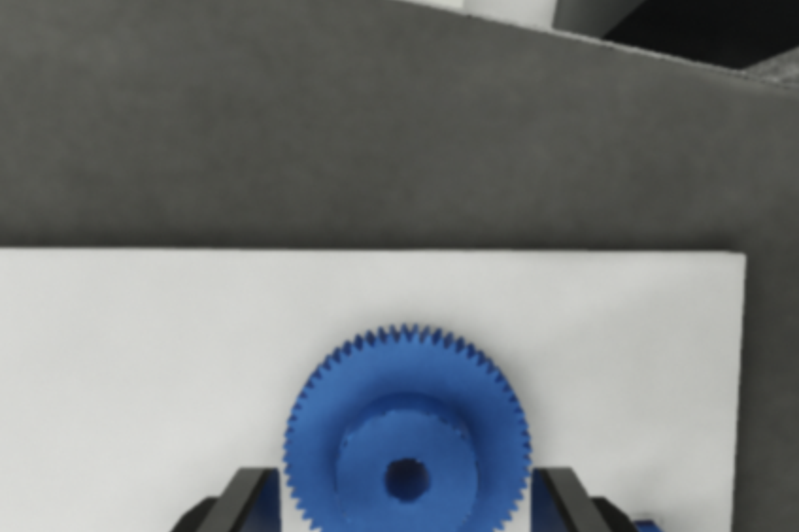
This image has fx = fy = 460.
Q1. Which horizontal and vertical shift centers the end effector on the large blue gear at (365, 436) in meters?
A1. left by 0.009 m, then up by 0.008 m

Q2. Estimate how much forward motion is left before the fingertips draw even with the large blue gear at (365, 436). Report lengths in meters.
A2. 0.017 m

